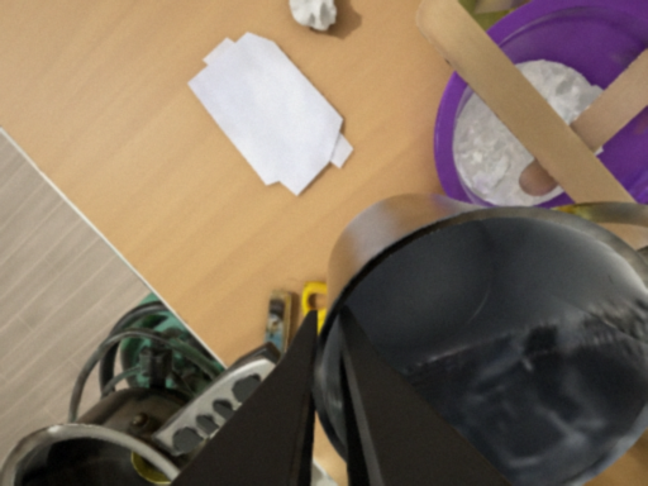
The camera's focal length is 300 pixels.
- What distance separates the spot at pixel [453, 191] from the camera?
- roughly 19.9 cm
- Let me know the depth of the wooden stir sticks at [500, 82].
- roughly 18.1 cm
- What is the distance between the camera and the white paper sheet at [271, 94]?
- roughly 24.5 cm
